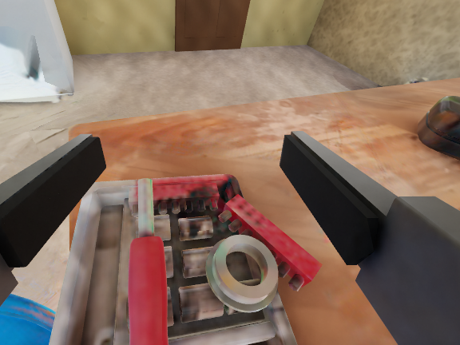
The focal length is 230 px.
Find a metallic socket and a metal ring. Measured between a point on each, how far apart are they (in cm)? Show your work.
Metallic socket: at (199, 295), depth ≈ 11.8 cm
Metal ring: at (269, 283), depth ≈ 11.4 cm
Offset in the image plane ≈ 3.6 cm
Depth offset = 11.8 - 11.4 = 0.4 cm
Distance = √(offset in the image plane² + depth offset²) = √(3.6² + 0.4²) = 3.6 cm
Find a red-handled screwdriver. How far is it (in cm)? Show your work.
Pixel: (144, 255)
Edge pixels: (128, 262), (165, 261)
Span in pixels = √((165 - 128)² + (262 - 261)²) = 37 px
Actual span ≈ 1.7 cm
Depth = focal length × actual span / span in pixels = 230 × 1.7 / 37 = 10.6 cm
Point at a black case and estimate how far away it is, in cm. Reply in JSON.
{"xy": [459, 128], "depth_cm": 25.2}
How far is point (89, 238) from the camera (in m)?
0.145
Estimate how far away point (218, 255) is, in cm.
12.0
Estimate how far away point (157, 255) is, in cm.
10.5
